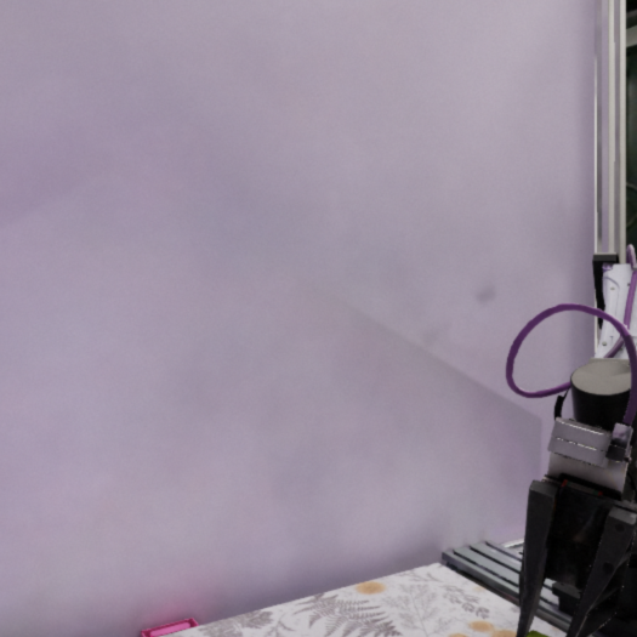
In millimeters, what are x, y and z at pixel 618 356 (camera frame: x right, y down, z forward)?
(302, 38, 797)

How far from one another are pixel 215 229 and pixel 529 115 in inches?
20.68

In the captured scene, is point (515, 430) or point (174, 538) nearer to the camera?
point (174, 538)

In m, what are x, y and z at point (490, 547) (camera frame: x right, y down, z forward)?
(0.256, 0.339, 1.191)

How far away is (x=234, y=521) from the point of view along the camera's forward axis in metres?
1.041

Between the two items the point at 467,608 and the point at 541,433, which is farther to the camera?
the point at 541,433

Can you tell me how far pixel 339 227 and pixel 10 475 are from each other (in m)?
0.489

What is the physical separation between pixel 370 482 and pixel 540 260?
0.429 meters

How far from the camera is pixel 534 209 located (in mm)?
1222

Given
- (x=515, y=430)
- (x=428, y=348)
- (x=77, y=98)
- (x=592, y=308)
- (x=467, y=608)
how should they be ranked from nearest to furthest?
(x=592, y=308) → (x=77, y=98) → (x=467, y=608) → (x=428, y=348) → (x=515, y=430)

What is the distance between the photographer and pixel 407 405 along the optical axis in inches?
45.01

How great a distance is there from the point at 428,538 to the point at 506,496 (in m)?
0.148

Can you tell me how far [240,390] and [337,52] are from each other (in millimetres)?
453

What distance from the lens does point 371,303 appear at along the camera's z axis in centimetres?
110.8

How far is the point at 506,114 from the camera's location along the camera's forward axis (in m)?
1.188

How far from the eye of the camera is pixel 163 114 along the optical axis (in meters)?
0.970

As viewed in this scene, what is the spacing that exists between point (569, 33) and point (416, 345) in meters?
0.548

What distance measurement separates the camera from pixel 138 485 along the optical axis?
98.6 centimetres

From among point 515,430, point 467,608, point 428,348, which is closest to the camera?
point 467,608

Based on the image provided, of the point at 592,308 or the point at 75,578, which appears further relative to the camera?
the point at 75,578

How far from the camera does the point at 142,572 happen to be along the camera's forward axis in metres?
0.995

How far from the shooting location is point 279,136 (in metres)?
1.034

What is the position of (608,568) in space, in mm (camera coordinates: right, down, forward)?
(219, 188, 598)
